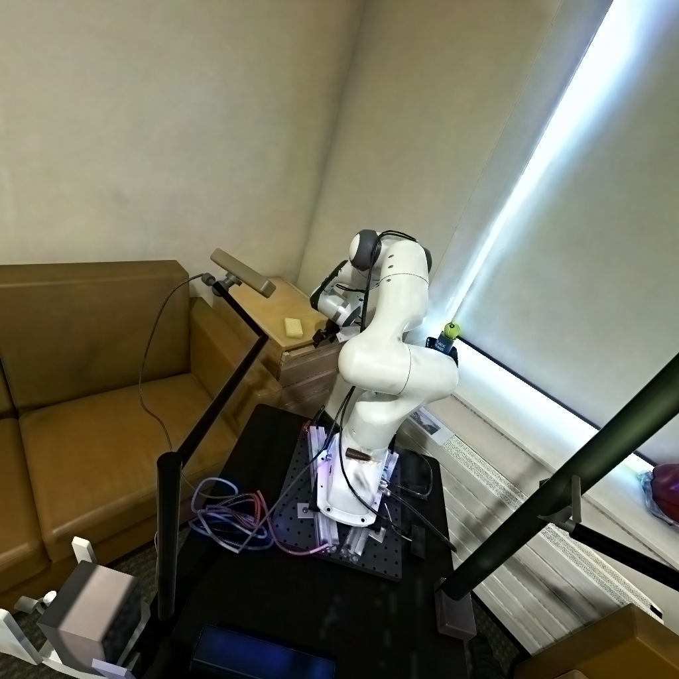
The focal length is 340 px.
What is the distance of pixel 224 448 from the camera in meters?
1.235

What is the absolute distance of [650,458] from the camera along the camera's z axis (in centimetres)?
124.4

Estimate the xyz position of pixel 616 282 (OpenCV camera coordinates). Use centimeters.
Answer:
(99.9, -20.5, 122.1)

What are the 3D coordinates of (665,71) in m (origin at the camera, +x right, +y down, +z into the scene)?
(1.006, -0.826, 1.045)

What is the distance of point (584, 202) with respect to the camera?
4.078 feet

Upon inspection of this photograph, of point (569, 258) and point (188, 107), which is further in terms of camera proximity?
point (569, 258)

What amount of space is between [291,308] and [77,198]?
2.853 feet

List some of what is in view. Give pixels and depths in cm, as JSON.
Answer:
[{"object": "drawer", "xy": [296, 373], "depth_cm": 148.4}, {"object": "grey-brown box", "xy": [85, 610], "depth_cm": 37.7}]

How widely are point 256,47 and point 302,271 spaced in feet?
3.210

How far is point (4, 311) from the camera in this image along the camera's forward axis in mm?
1017

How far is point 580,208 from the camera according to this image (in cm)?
125.4

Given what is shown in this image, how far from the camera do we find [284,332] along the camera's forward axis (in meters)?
1.439

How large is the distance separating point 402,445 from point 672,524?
877 mm

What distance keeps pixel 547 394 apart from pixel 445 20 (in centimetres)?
145.0

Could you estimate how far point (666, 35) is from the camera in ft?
3.376

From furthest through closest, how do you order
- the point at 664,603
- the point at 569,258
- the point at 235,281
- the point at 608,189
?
the point at 569,258, the point at 608,189, the point at 664,603, the point at 235,281

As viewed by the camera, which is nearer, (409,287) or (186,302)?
(409,287)

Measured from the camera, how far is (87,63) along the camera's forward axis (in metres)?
0.953
